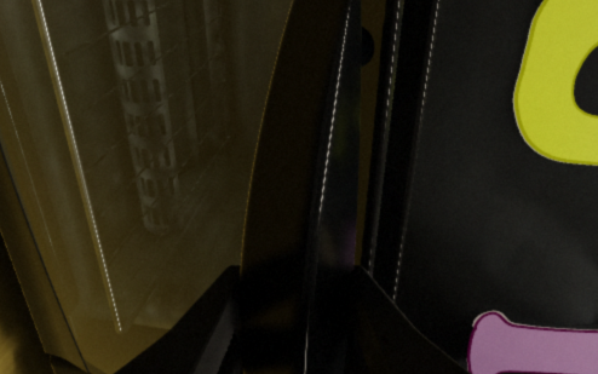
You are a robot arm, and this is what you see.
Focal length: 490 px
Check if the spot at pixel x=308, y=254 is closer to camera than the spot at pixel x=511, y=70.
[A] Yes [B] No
[A]
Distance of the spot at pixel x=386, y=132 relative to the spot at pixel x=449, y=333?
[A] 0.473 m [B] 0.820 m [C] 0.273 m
[B]
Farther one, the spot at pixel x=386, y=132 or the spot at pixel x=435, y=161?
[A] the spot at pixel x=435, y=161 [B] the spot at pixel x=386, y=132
[A]
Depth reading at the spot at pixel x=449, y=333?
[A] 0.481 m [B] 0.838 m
[B]
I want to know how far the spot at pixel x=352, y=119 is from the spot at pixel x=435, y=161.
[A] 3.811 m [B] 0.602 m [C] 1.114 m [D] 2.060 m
[B]
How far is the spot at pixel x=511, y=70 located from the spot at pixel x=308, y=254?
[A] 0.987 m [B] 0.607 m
[B]
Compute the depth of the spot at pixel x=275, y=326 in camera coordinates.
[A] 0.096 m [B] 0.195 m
[A]
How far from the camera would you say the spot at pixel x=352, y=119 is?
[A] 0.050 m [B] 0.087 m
[B]
